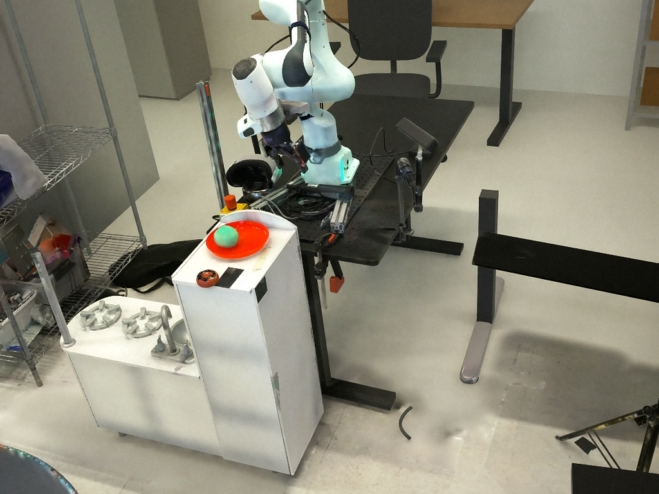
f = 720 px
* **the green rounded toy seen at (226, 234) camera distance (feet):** 6.6
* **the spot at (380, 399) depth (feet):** 8.4
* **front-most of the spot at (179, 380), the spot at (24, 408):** spot at (179, 380)
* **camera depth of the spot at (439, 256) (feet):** 10.9
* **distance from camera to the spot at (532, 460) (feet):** 7.6
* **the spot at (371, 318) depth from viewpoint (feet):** 9.9
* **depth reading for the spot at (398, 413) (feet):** 8.4
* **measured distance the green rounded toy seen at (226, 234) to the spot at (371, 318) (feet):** 3.8
